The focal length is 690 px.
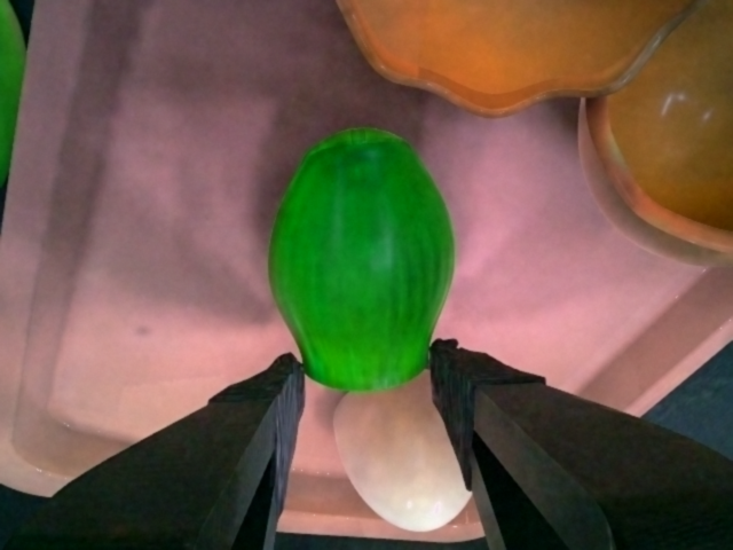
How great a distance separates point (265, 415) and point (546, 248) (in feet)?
0.23

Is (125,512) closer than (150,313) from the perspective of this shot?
Yes

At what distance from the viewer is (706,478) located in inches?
3.06

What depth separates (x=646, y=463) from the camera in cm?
8.3

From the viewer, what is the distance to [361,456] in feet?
0.54

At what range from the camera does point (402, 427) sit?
16.1 centimetres

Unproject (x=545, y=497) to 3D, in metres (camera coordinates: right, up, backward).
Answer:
(0.023, -0.029, -0.090)

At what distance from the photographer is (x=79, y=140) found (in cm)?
11.0

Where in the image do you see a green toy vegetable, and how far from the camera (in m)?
[355, 277], 0.117 m

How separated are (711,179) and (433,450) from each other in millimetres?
82

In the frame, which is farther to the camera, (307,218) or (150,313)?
(150,313)

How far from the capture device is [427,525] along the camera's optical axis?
16.0 cm

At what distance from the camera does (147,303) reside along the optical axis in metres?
0.15

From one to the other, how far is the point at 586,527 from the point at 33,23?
0.309ft

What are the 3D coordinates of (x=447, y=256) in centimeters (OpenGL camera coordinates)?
(1.4, 0.3, -12.5)

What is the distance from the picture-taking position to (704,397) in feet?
0.65

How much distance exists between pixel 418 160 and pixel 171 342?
0.247 feet

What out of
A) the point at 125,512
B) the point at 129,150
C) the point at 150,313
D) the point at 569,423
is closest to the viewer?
the point at 125,512
